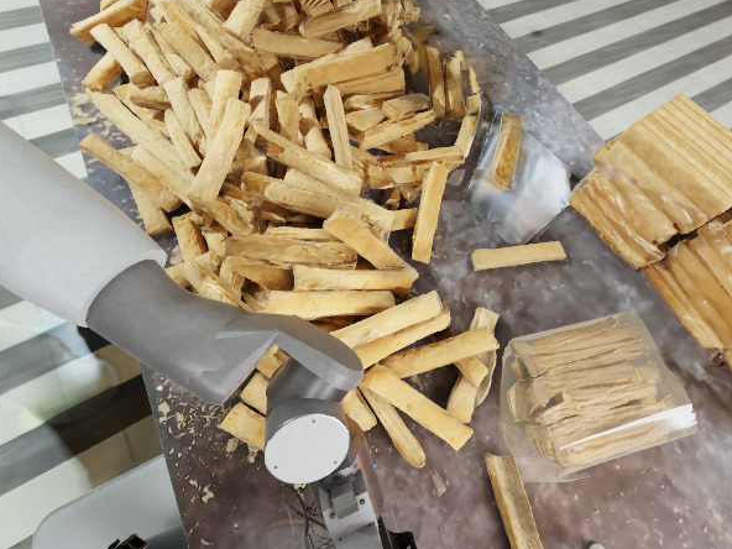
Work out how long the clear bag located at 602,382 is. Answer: Approx. 271 mm.
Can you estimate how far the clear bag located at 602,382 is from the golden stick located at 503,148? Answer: Approx. 481 mm.
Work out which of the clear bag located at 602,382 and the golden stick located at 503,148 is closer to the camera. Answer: The clear bag.
